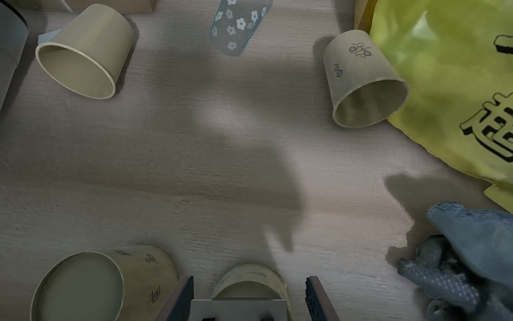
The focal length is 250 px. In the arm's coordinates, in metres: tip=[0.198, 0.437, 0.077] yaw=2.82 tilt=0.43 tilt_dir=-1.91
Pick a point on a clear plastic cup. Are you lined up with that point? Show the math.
Clear plastic cup: at (239, 32)
Going straight down, the gripper lands at: (250, 283)
Offset right in the image: about -0.013 m
Offset up in the image: about 0.257 m
Image right, in the arm's axes = (cos(yaw), sin(yaw)) = (cos(2.82), sin(2.82)) = (-0.949, 0.316)
Image up, in the arm's axes = (-sin(yaw), cos(yaw)) = (-0.316, -0.949)
Move = offset right * image right + offset up * image up = -0.013 * (-0.949, 0.316) + 0.257 * (-0.316, -0.949) = (-0.069, -0.248) m
Goal = tip + move = (0.198, 0.437) + (-0.069, -0.248) = (0.129, 0.189) m
Length of the move = sqrt((-0.069)^2 + (-0.248)^2) = 0.257 m
Lined up (within 0.02 m)? 0.257 >= 0.02, so no
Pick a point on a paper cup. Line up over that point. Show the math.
Paper cup: at (376, 94)
Going straight down, the gripper lands at: (250, 283)
Offset right in the image: about 0.140 m
Offset up in the image: about 0.191 m
Image right, in the arm's axes = (cos(yaw), sin(yaw)) = (cos(2.82), sin(2.82)) = (-0.949, 0.316)
Image up, in the arm's axes = (-sin(yaw), cos(yaw)) = (-0.316, -0.949)
Move = offset right * image right + offset up * image up = 0.140 * (-0.949, 0.316) + 0.191 * (-0.316, -0.949) = (-0.193, -0.137) m
Goal = tip + move = (0.198, 0.437) + (-0.193, -0.137) = (0.005, 0.300) m
Length of the move = sqrt((-0.193)^2 + (-0.137)^2) = 0.237 m
Already lined up (within 0.02 m)? 0.237 >= 0.02, so no
